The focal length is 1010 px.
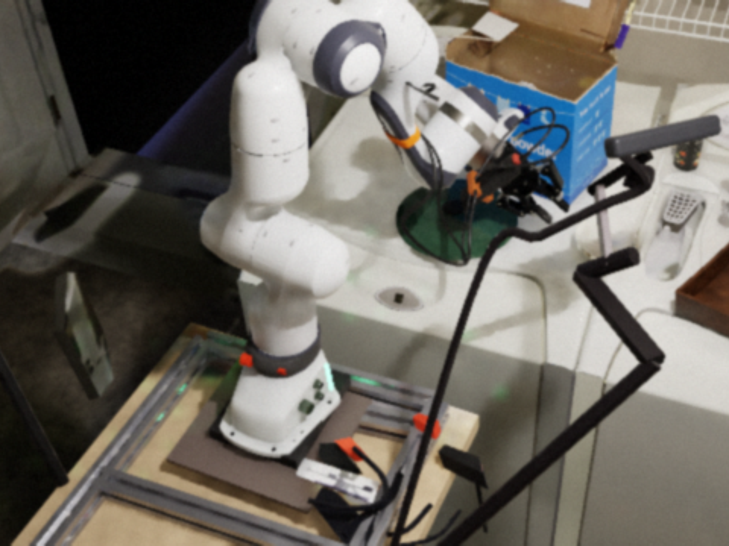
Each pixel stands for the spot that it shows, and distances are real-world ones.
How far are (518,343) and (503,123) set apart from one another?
398 millimetres

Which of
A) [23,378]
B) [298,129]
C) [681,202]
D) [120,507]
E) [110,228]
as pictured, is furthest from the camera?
[110,228]

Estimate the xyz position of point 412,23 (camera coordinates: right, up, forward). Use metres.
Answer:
(0.068, 0.356, 1.437)

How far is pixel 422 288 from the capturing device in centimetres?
190.4

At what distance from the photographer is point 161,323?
3.23 m

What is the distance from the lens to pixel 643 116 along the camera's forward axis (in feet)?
6.87

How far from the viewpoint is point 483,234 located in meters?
1.92

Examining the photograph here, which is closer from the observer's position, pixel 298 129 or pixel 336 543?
pixel 298 129

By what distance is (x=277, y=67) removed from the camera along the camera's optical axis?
1361 mm

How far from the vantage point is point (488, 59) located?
2081mm

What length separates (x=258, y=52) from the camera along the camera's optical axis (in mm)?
1401

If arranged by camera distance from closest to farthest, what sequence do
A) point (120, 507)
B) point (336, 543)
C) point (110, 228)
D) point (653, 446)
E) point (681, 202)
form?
point (336, 543) → point (120, 507) → point (653, 446) → point (681, 202) → point (110, 228)

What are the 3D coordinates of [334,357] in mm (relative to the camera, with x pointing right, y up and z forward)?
(-60, -172, 2054)

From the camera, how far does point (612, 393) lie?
134.2cm

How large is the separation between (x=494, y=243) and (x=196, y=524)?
0.67m

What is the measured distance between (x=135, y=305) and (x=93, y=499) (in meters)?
1.68

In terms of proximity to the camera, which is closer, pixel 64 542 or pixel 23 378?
pixel 64 542

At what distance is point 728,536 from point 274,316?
100.6 cm

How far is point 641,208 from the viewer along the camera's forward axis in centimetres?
196.2

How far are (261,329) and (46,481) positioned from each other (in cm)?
147.5

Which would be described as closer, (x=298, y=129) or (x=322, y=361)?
(x=298, y=129)

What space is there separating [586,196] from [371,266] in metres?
0.46

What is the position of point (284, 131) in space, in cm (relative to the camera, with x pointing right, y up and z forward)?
(-10.9, 19.3, 137.4)
